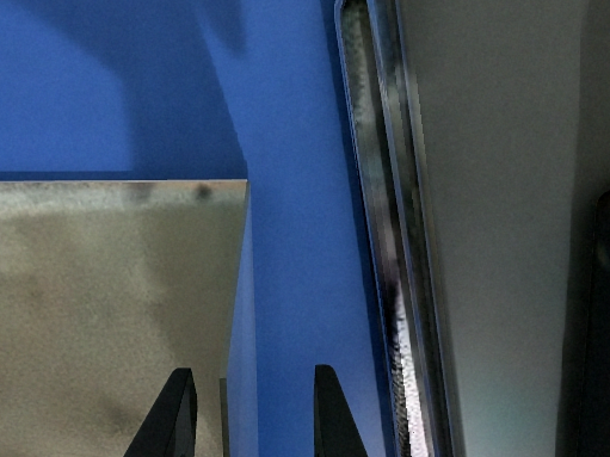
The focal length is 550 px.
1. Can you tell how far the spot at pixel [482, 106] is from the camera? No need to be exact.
around 9 cm
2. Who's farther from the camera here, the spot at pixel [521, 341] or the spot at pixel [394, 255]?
the spot at pixel [394, 255]
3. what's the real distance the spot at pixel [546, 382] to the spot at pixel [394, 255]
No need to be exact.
around 4 cm
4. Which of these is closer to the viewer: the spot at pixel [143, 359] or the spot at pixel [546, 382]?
the spot at pixel [546, 382]
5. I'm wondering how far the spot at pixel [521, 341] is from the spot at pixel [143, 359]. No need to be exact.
around 11 cm
